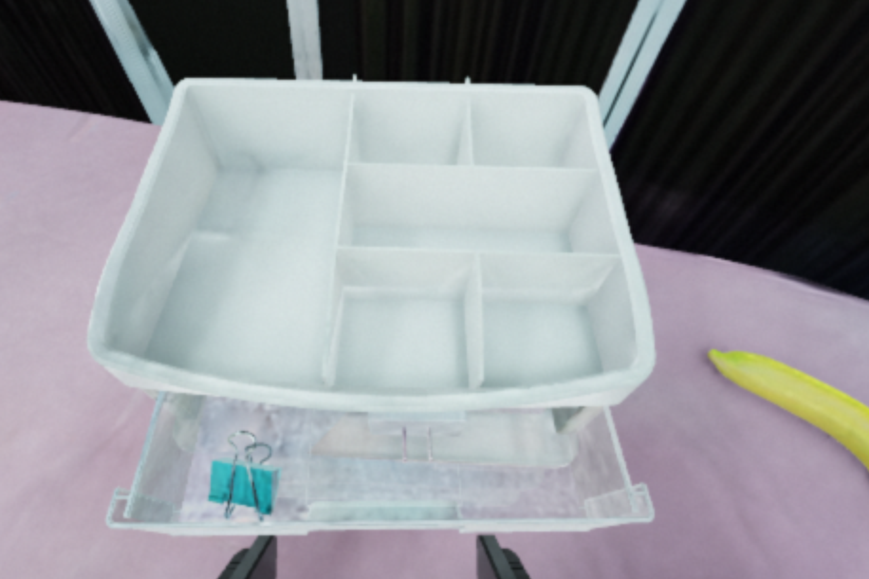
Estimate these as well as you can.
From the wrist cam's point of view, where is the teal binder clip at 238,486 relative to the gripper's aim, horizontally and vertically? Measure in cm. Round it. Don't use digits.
left: seven centimetres / up: two centimetres
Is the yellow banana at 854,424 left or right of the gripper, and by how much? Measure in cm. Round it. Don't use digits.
right: thirty-seven centimetres
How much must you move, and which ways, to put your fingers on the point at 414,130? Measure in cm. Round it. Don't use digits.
right: two centimetres / up: twenty centimetres / forward: three centimetres
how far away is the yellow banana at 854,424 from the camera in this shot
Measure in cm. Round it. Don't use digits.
thirty-four centimetres
